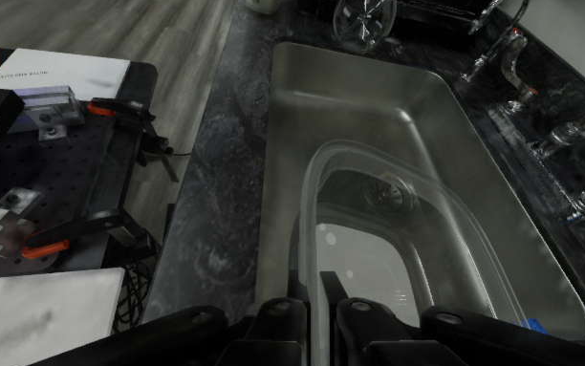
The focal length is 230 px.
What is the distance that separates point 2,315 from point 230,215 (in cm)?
27.4

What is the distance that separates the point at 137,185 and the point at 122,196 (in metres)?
0.940

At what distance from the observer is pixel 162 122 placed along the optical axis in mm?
1416

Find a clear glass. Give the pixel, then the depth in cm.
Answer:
(356, 30), 43.9 cm

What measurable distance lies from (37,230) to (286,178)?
358 millimetres

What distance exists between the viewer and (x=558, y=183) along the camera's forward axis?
0.326 m

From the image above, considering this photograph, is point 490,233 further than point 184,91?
No

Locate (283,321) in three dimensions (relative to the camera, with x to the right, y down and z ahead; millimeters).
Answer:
(-2, 30, 49)

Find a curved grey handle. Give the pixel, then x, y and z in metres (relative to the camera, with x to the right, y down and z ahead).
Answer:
(519, 41), at (0.411, -0.255, 0.407)

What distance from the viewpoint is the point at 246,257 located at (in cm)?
21.8

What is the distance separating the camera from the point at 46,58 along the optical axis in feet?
1.597

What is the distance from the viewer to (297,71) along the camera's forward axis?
1.773ft

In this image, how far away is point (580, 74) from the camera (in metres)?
0.388

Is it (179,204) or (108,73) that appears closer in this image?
(179,204)

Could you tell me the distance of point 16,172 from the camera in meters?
0.339

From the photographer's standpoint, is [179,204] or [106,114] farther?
[106,114]

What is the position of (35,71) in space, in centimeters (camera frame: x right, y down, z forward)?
(-49.2, -21.5, 46.3)

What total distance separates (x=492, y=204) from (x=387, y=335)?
1.546ft

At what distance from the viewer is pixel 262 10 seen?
50.2 centimetres
